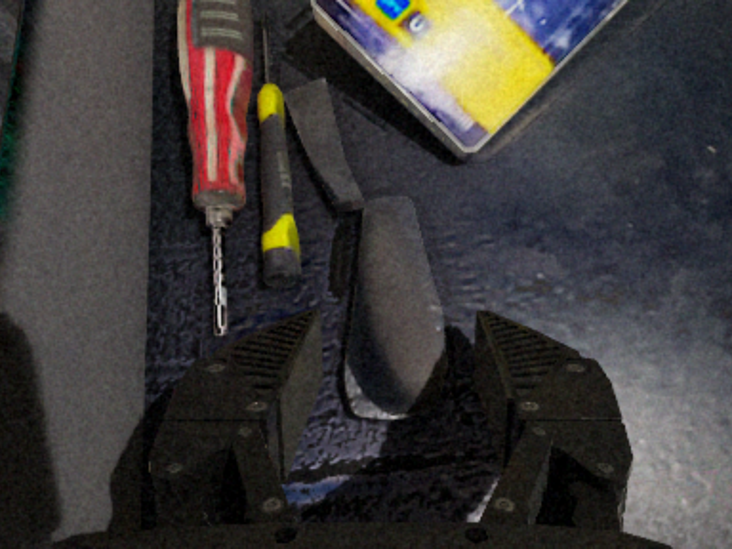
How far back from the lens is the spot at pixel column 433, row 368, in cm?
around 20.4 centimetres
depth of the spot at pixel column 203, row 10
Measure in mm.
around 240 millimetres
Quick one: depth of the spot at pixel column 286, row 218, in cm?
around 22.9 centimetres
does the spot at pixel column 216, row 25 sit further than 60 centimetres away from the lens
no
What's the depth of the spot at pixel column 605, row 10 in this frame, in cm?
around 23.0 centimetres
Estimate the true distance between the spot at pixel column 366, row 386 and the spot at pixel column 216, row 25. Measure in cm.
around 16.2 centimetres
